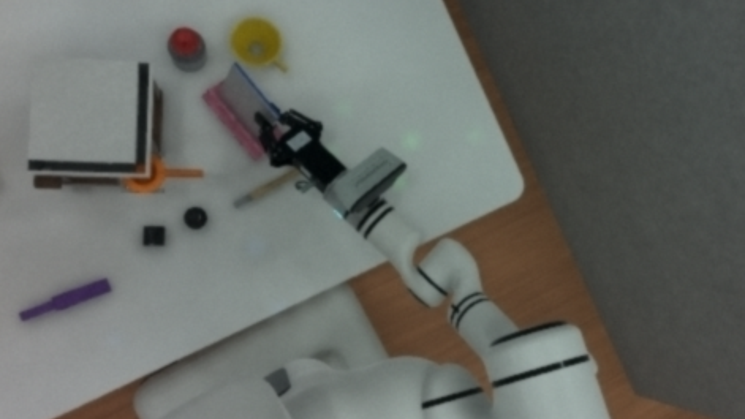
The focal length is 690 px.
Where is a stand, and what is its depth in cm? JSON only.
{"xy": [71, 138], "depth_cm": 84.9}
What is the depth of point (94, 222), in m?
0.975
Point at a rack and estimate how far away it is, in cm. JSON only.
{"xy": [245, 139], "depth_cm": 103.1}
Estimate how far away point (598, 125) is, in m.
1.557
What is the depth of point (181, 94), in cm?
102.2
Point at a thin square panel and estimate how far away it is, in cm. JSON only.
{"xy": [245, 97], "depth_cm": 96.8}
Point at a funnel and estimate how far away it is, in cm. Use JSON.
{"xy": [252, 30], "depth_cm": 102.7}
